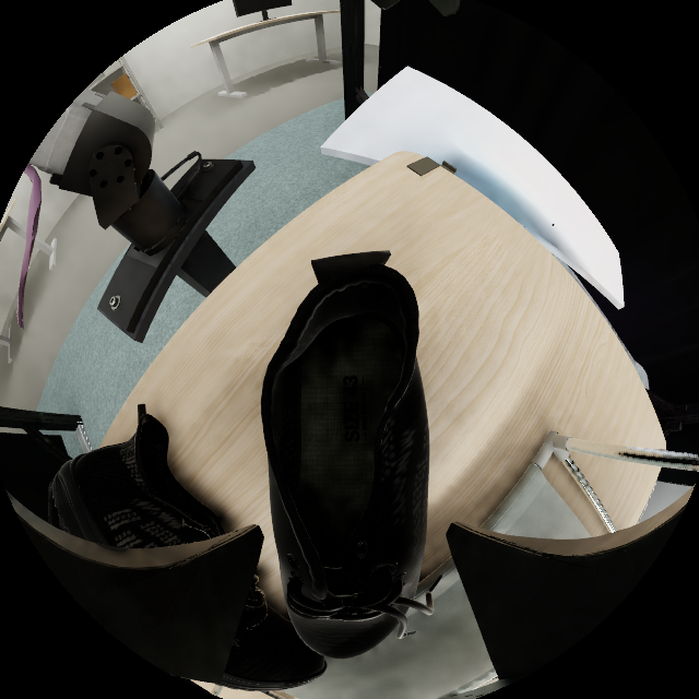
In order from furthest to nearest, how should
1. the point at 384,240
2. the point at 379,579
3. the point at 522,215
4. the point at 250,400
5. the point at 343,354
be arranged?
the point at 522,215, the point at 384,240, the point at 250,400, the point at 343,354, the point at 379,579

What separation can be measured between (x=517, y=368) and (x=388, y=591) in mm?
189

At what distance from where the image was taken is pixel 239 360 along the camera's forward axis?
189 mm

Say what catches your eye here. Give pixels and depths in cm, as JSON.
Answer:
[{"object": "black sneaker", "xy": [335, 501], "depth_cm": 14.6}]

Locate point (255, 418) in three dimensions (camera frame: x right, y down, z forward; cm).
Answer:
(-7.1, 5.2, 17.9)

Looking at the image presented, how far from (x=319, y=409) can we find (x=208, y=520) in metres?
0.138

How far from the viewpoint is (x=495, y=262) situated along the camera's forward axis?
0.203 meters

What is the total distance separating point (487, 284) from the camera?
0.198m

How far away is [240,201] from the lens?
0.996m

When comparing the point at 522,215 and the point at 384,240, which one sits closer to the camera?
the point at 384,240

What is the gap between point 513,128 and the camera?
0.585 m

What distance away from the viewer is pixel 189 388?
7.27 inches

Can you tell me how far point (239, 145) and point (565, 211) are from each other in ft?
5.564

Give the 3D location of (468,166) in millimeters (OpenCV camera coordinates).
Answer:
(231, -357, 372)

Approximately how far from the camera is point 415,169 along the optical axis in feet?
0.739

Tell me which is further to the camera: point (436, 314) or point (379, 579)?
point (436, 314)

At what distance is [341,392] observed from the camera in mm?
157

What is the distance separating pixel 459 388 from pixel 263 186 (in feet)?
4.162
